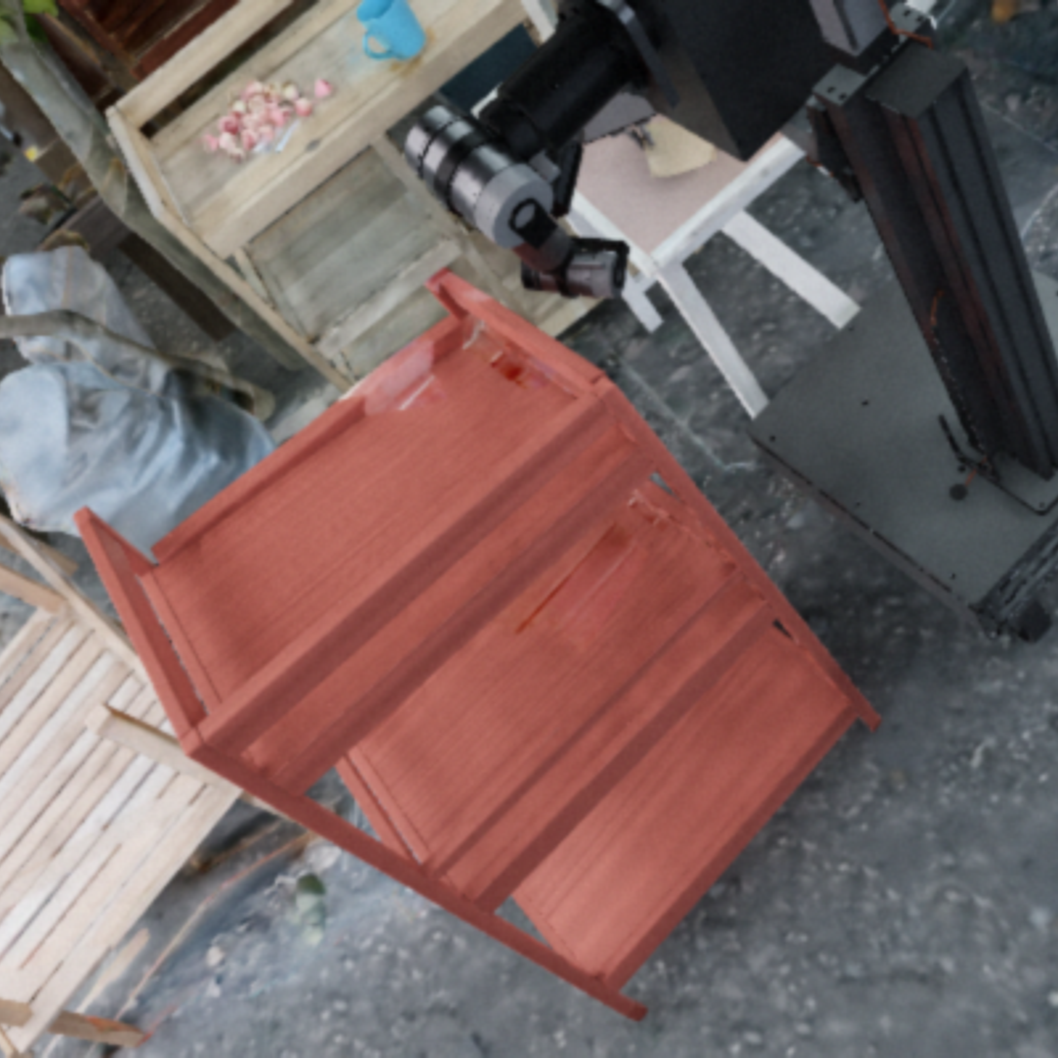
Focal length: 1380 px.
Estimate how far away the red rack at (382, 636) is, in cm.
169.4
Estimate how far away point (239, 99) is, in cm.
264.2
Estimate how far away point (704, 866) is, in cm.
225.3
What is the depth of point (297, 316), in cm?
281.8
